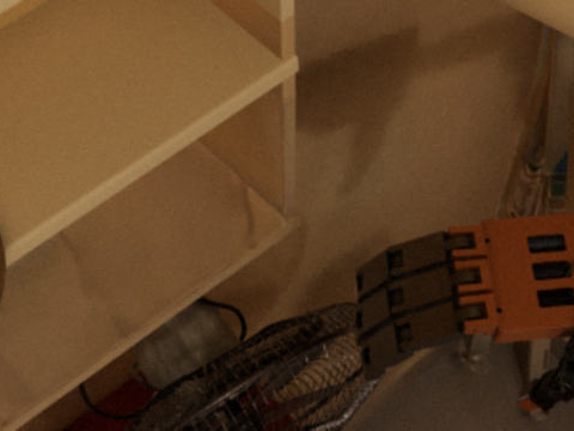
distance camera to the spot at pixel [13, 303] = 1.56 metres
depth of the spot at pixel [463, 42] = 2.17 metres
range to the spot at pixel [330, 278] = 2.41 metres
